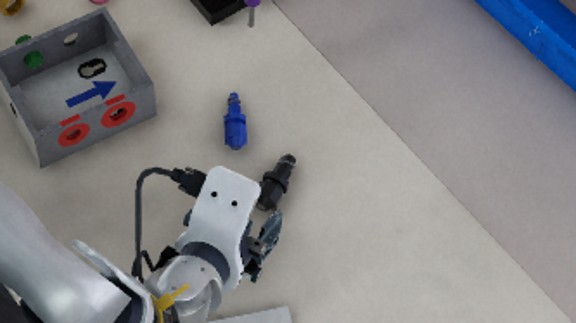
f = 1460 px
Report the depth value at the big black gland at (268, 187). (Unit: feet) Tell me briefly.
Somewhere near 4.6 ft.
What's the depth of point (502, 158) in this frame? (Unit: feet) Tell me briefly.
4.8 ft or so.
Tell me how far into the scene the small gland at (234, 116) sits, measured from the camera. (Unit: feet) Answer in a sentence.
The depth is 4.7 ft.
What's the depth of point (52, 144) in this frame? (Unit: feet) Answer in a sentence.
I'd estimate 4.6 ft.
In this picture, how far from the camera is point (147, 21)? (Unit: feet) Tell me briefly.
About 5.0 ft.
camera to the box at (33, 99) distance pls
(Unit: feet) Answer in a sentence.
The camera is 4.8 ft from the box at (33, 99).
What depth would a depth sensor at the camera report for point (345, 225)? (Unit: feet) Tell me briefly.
Depth: 4.6 ft.
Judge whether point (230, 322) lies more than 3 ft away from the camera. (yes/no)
yes
